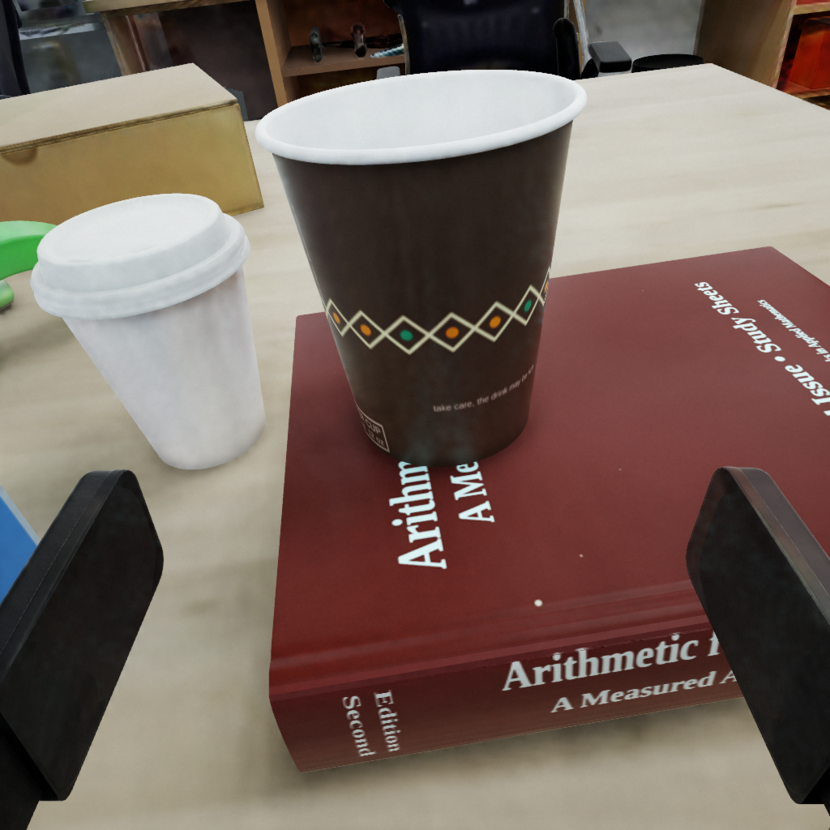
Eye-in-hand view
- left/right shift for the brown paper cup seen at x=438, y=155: right by 0.4 centimeters
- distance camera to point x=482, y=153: 14.1 centimeters
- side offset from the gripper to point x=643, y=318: right by 9.8 centimeters
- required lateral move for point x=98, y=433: left
